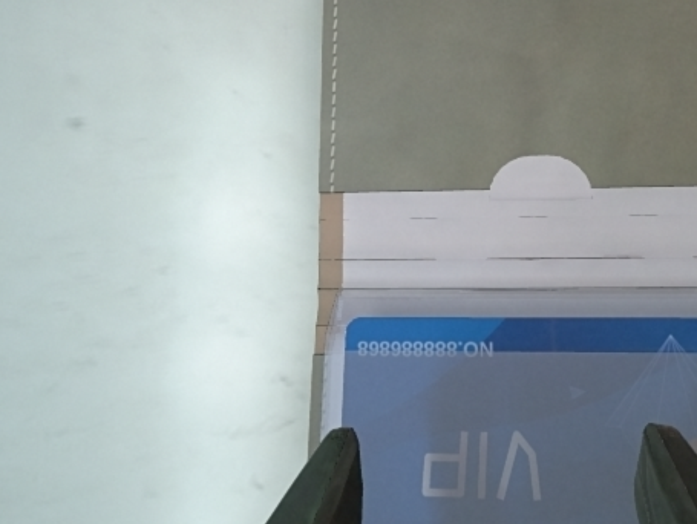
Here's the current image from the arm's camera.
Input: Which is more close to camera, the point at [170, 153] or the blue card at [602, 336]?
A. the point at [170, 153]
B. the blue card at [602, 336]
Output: B. the blue card at [602, 336]
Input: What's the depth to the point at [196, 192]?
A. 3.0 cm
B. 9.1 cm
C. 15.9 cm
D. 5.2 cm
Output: C. 15.9 cm
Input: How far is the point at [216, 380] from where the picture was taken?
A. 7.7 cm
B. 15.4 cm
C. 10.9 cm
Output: B. 15.4 cm
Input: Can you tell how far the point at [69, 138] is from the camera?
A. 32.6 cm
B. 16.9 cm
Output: B. 16.9 cm
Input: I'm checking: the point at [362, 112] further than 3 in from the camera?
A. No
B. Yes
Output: B. Yes
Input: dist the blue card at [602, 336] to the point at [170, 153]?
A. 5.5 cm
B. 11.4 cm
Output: B. 11.4 cm
